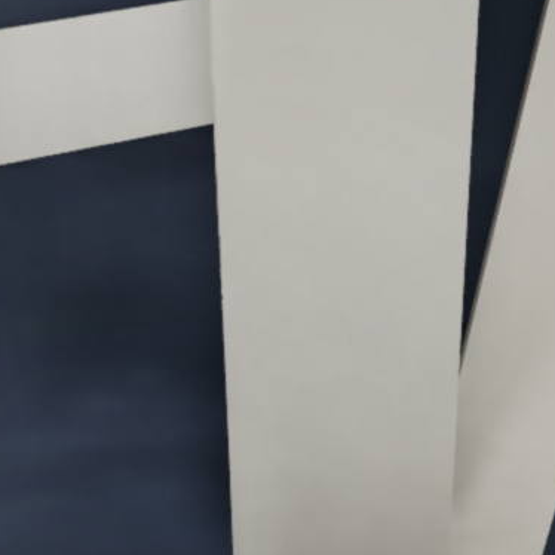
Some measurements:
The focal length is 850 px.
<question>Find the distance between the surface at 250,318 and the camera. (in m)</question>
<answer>0.095 meters</answer>
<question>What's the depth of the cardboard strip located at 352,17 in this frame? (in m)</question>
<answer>0.083 meters</answer>
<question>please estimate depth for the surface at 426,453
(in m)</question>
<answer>0.098 meters</answer>
